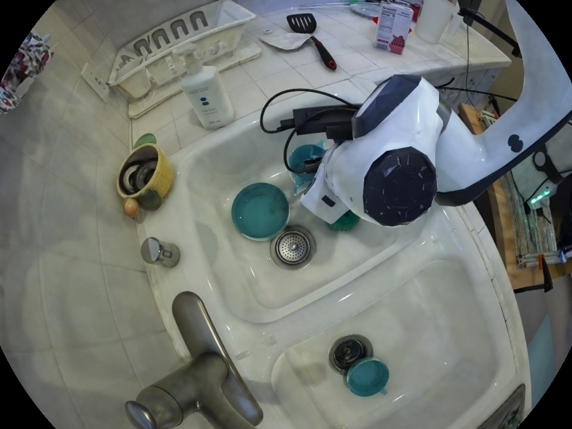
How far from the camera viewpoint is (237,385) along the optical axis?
25.9cm

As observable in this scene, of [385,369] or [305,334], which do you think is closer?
[305,334]

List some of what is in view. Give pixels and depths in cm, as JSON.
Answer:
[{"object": "teal dish", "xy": [272, 213], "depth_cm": 56.6}, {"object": "faucet", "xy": [151, 401], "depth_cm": 11.7}, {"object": "crumpled white paper towel", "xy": [270, 39], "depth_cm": 53.2}, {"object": "yellow bowl", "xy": [156, 190], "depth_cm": 34.0}, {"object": "white dish rack", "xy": [224, 33], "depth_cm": 42.3}, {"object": "white soap bottle", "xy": [212, 102], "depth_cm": 35.8}]

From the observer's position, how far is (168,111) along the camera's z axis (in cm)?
47.3

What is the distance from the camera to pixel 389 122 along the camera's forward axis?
170 millimetres

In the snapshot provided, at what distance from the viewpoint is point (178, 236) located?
1.156 ft

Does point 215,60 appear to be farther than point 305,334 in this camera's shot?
Yes

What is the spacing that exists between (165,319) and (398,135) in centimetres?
41.9

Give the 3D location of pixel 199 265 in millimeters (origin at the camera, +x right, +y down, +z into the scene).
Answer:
(-143, 85, 334)

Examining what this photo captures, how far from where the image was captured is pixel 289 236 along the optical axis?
1.820 ft

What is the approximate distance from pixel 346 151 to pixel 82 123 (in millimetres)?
472

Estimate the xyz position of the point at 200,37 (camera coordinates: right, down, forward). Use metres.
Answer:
(-0.217, -0.447, 0.389)

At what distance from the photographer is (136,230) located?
0.358 meters

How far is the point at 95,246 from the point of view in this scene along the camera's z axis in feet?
0.749

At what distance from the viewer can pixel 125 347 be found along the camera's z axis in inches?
7.55

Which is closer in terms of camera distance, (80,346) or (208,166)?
(80,346)

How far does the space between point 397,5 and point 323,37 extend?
0.886ft

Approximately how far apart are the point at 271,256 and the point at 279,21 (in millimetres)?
855
